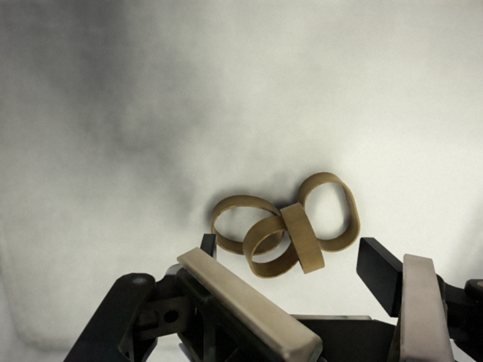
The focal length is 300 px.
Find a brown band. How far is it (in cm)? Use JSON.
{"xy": [255, 234], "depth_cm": 17.0}
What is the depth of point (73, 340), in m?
0.221
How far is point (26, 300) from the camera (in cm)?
20.1
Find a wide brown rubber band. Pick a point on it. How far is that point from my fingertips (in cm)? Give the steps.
Where the fingertips would meet: at (285, 244), depth ≈ 17.1 cm
Wide brown rubber band: at (300, 235), depth ≈ 15.8 cm
Ahead = object depth - fingertip depth = 15.8 - 17.1 = -1.3 cm
Right of the fingertips ≈ 0.6 cm
Down from the fingertips ≈ -0.7 cm
Distance = sqrt(ahead^2 + right^2 + down^2) = sqrt((-1.3)^2 + 0.6^2 + (-0.7)^2) = 1.6 cm
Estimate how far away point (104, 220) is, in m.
0.182
